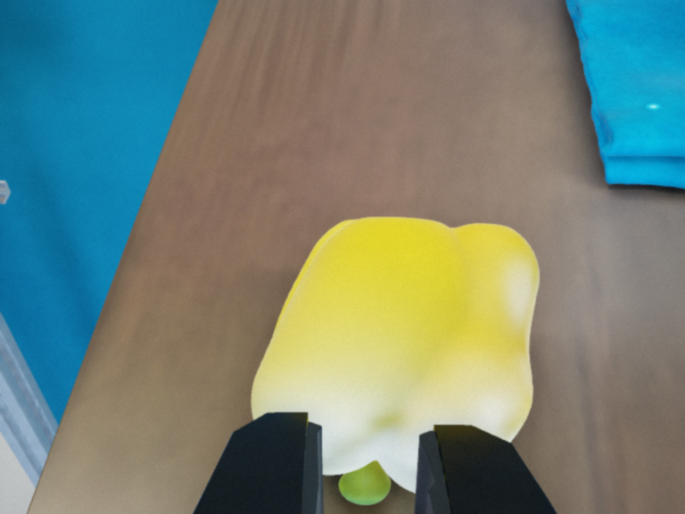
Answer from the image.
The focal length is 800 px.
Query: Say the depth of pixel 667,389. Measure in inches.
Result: 6.7 in
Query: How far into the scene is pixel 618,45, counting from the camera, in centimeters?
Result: 23.6 cm
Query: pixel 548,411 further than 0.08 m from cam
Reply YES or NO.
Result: YES
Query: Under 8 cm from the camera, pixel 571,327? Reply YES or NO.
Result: NO
